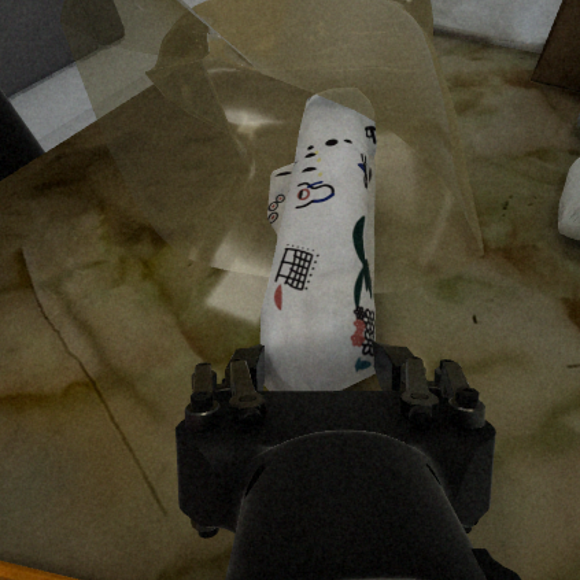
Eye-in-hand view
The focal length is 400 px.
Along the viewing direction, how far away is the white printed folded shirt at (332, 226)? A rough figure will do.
25 cm.
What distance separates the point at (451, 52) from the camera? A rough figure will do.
51 cm.
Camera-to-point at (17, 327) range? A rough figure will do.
32 cm.
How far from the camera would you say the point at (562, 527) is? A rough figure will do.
21 cm.
